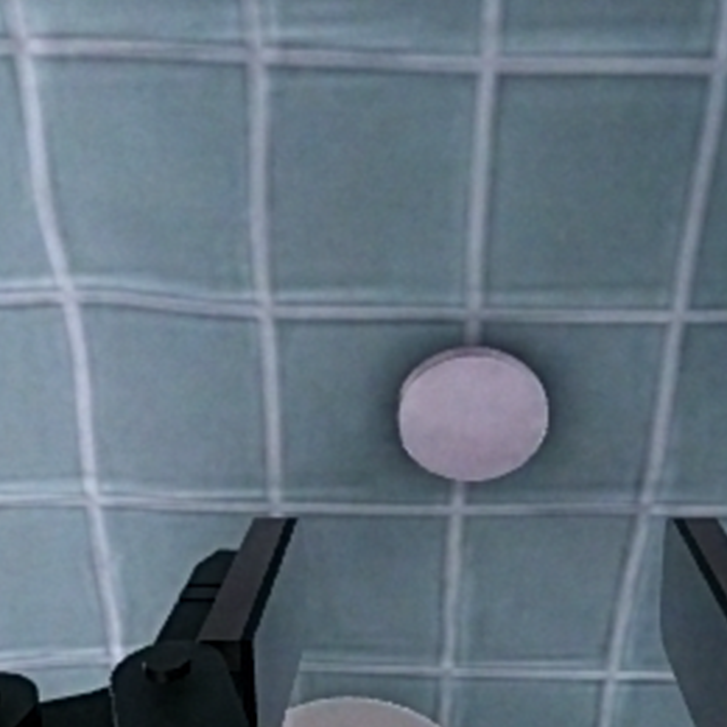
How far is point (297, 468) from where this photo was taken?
0.686 feet

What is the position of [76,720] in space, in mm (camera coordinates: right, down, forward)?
(-30, 38, 112)

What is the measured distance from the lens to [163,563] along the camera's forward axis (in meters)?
0.23

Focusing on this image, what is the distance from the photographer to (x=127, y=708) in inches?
4.14

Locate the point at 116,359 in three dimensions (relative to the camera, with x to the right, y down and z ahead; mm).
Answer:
(-48, -1, 201)

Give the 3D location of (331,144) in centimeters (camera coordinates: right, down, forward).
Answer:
(-0.5, -3.9, 17.4)

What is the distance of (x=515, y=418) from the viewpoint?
0.624 ft

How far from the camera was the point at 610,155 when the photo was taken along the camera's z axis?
171 millimetres

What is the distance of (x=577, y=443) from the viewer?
201 millimetres

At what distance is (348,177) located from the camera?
0.18 metres

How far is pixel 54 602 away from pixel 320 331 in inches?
3.65

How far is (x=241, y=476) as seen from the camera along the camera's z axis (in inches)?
8.32

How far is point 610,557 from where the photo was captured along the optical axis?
0.21 meters
